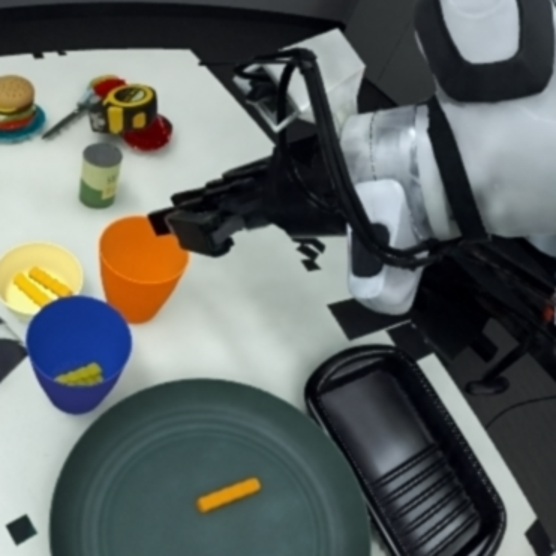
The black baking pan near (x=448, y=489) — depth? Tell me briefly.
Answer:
44.8 cm, roughly.
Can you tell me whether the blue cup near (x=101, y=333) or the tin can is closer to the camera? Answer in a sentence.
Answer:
That would be the blue cup.
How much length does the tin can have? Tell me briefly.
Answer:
Looks like 7.3 cm.
